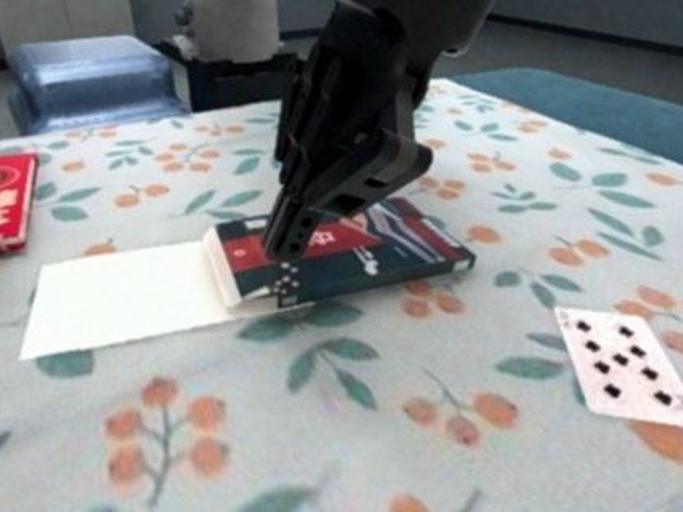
Q: Let me know the depth of point x=393, y=318. Answer in centimeters.
A: I'd say 28.7cm.
Q: How much extra depth does point x=262, y=97 have over point x=428, y=328, in centimeters?
A: The gap is 49.6cm.
Q: Tell me the distance from the camera to point x=553, y=244. Answer in centimeters.
A: About 37.6cm from the camera.
Q: Say which is nearer to the lens: point x=364, y=364 or point x=586, y=184.
A: Point x=364, y=364 is nearer.
Q: what depth is point x=511, y=104 at
Answer in centimeters.
A: Somewhere near 68.3cm.
Q: Could you work out the distance between point x=262, y=97 and point x=586, y=184, in centimeters?
A: Estimated: 52.7cm.
